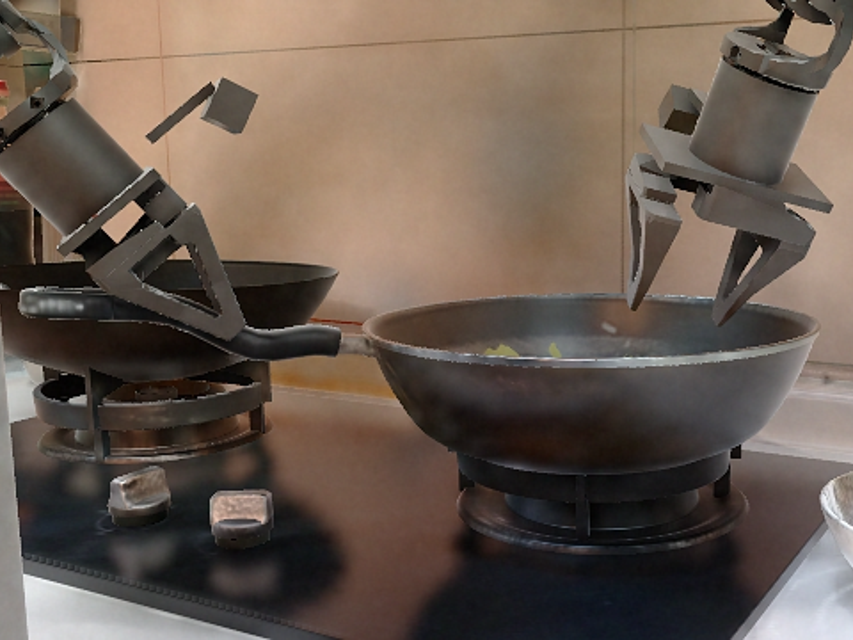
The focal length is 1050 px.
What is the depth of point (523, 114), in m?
1.051
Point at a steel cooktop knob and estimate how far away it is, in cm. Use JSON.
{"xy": [141, 500], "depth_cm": 72.0}
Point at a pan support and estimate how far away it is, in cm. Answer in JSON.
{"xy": [75, 386], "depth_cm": 98.8}
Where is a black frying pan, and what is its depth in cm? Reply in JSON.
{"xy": [534, 413], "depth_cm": 59.7}
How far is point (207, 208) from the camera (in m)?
1.259
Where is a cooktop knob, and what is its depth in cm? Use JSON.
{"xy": [247, 523], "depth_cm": 67.3}
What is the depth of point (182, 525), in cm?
71.9
